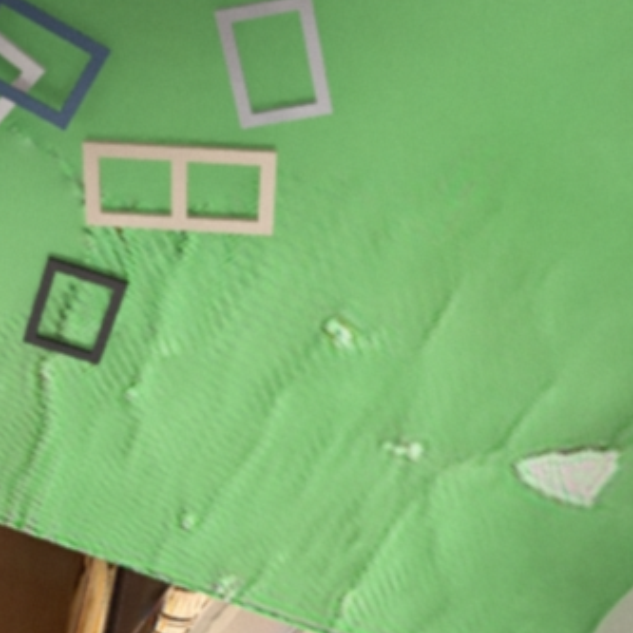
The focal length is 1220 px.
Prompt: how far is it the spot at pixel (75, 101) to the spot at pixel (50, 348)
Use mm.
Response: Estimated: 50 mm.

Prompt: Say which is nearer to the lens: the spot at pixel (95, 346) or the spot at pixel (18, 99).
Response: That would be the spot at pixel (18, 99).

Prompt: Find the depth of the spot at pixel (75, 101). Use mm.
Response: Roughly 179 mm from the viewpoint.

